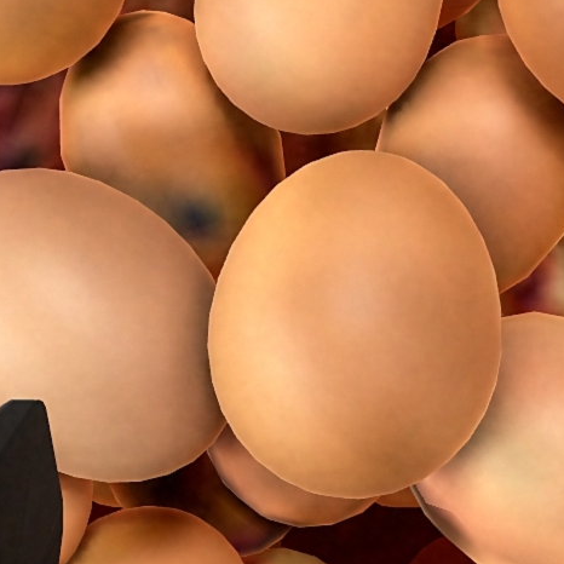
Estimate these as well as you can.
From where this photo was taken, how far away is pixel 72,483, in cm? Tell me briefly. The camera sees pixel 72,483 at a depth of 17.6 centimeters.
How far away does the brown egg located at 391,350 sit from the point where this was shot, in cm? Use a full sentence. In this image, the depth of the brown egg located at 391,350 is roughly 13.2 centimeters.
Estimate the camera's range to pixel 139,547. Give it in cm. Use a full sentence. From where the picture was taken, pixel 139,547 is about 18.2 centimeters away.
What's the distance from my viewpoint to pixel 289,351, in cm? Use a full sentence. The distance from the camera to pixel 289,351 comes out to 13.4 centimeters.
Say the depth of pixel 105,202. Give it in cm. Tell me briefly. The distance from the camera to pixel 105,202 is 15.8 centimeters.
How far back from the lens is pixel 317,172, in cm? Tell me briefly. The photo places pixel 317,172 at a depth of 14.6 centimeters.
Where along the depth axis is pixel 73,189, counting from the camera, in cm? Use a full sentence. Seen from the camera, pixel 73,189 lies at a depth of 15.8 centimeters.
